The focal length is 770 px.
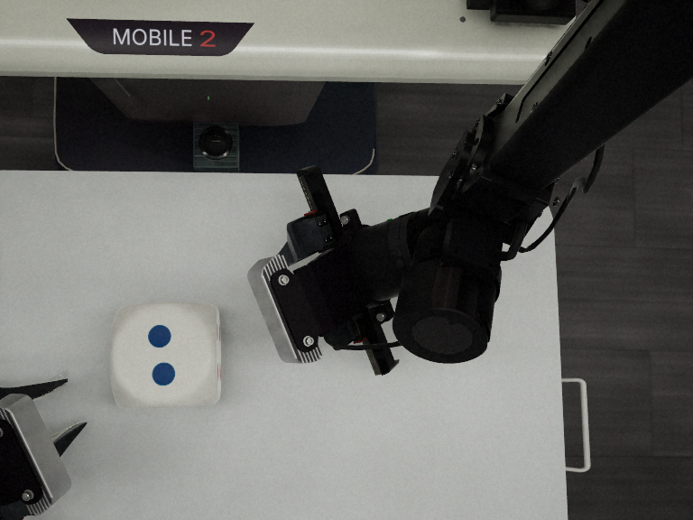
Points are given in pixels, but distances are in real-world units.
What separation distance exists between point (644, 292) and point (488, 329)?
3.457ft

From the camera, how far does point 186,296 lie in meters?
0.68

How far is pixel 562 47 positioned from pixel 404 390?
390 mm

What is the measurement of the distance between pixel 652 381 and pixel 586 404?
0.75 m

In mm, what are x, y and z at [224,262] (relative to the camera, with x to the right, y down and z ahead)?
(-110, 2, 691)

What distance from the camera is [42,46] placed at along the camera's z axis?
0.61 metres

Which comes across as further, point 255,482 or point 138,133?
point 138,133

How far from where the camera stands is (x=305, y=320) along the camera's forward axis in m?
0.52

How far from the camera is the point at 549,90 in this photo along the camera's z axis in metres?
0.37

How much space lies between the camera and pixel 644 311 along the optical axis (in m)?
1.42

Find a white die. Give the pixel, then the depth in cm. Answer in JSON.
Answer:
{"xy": [180, 374], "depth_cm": 59.5}

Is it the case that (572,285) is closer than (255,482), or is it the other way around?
(255,482)

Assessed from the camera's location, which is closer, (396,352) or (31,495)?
(31,495)

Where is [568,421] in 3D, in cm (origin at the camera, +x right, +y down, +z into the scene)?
(39.8, 28.9, 138.2)

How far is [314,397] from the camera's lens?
2.250 feet

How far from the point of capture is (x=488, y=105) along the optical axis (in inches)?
56.55

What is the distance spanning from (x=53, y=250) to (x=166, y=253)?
0.10 m

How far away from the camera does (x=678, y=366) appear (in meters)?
1.42
